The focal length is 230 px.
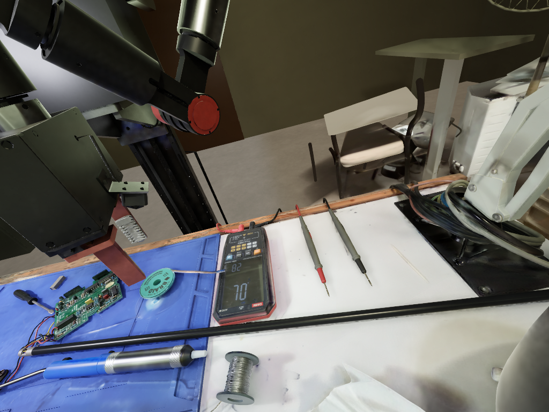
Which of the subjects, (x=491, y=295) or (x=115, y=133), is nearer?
(x=491, y=295)

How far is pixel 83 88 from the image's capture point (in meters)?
0.40

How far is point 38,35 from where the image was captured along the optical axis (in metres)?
0.20

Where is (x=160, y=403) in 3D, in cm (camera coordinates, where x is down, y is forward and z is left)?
(18.4, 21.3, 10.6)

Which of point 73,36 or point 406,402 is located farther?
point 73,36

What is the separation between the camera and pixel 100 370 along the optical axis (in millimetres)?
233

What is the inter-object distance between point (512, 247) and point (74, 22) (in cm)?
45.6

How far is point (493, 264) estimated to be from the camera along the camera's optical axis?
25.1cm

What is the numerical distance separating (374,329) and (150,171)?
2.552 feet

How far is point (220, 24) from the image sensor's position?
34.9 centimetres

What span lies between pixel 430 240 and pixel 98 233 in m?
0.36

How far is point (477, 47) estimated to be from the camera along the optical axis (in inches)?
39.99

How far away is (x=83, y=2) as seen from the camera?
34.5 centimetres

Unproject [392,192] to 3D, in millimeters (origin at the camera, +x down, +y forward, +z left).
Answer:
(-23, 382, -198)

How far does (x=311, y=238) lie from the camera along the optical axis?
33.2cm

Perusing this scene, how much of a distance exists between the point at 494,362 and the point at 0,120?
0.43 m

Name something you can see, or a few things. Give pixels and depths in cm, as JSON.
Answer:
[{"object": "silver solder wire spool", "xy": [235, 379], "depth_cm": 19.5}, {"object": "long black rod", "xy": [338, 317], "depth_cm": 23.2}, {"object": "black handled small screwdriver", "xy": [19, 295], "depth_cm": 36.0}, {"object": "grey-green multimeter probe", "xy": [340, 227], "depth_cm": 33.5}, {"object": "teal desoldering braid spool", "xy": [153, 281], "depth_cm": 32.5}, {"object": "green circuit board", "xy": [67, 313], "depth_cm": 31.9}]

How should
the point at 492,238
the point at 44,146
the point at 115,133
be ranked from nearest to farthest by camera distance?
the point at 44,146
the point at 492,238
the point at 115,133
